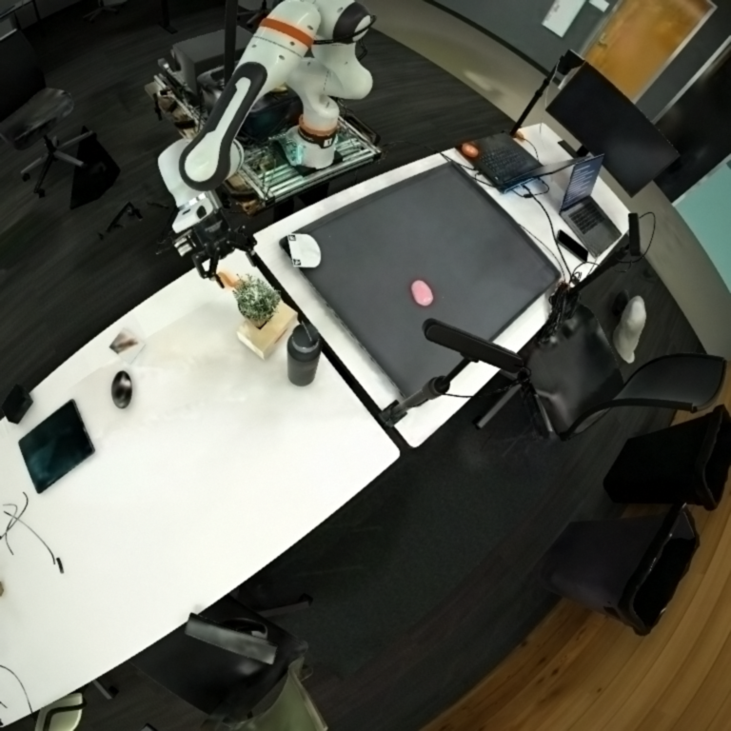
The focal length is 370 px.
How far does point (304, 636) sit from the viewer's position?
1.323 metres

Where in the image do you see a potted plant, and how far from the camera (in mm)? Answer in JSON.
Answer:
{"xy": [257, 298], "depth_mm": 753}

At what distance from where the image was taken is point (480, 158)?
4.260 feet

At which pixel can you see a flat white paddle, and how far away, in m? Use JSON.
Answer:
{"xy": [309, 252], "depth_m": 1.006}

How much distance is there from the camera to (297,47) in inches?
18.93

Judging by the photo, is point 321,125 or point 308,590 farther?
point 308,590

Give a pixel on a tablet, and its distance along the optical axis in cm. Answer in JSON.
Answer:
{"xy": [38, 448], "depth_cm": 69.5}

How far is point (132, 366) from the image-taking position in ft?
2.730

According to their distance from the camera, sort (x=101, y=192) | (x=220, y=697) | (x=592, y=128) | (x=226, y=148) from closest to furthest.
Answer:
(x=226, y=148) → (x=220, y=697) → (x=592, y=128) → (x=101, y=192)

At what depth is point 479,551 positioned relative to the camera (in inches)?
62.89

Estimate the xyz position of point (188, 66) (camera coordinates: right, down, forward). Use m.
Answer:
(-0.754, -1.279, 1.065)

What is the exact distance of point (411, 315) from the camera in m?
1.025

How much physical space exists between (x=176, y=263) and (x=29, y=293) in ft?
3.259

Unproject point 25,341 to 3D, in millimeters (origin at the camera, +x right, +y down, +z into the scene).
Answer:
(-1880, -134, 1403)

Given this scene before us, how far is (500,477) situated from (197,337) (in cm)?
155.1

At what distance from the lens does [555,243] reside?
4.172 ft

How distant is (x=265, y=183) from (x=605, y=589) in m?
2.014

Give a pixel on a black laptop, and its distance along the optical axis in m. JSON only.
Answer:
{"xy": [508, 156], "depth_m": 1.352}

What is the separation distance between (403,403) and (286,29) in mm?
814

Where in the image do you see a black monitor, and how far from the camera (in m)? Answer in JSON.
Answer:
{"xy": [622, 146], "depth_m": 1.313}

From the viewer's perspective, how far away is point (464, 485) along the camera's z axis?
1683mm

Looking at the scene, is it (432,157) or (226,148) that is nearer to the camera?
(226,148)
